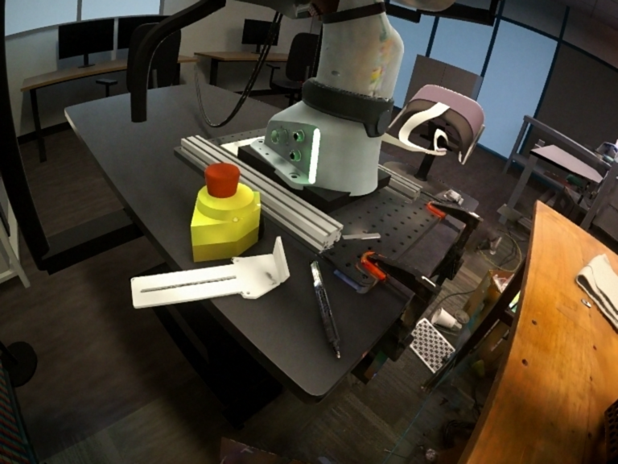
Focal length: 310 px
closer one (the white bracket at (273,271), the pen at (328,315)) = The pen.
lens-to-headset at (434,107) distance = 21 inches.
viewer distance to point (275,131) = 17 inches.
